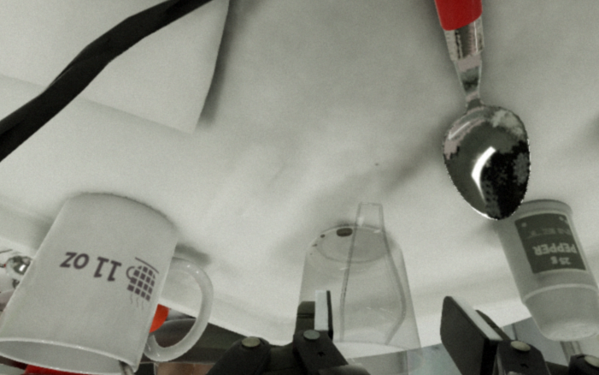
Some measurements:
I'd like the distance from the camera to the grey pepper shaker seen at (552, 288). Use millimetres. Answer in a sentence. The estimated depth of the grey pepper shaker seen at (552, 288) from the camera is 188 mm.
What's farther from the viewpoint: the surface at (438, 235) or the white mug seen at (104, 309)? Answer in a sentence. Comparing the surface at (438, 235) with the white mug seen at (104, 309), the object at greater depth is the surface at (438, 235).
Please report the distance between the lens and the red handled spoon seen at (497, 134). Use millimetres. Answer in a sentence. The red handled spoon seen at (497, 134) has a depth from the camera of 176 mm.
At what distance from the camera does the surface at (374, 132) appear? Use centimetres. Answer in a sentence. The camera is separated from the surface at (374, 132) by 18.4 cm.
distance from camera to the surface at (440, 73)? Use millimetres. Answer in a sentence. The z-distance from the camera to the surface at (440, 73) is 156 mm.
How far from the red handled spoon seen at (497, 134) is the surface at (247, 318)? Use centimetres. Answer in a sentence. The distance from the surface at (247, 318) to the red handled spoon seen at (497, 134) is 30.4 cm.
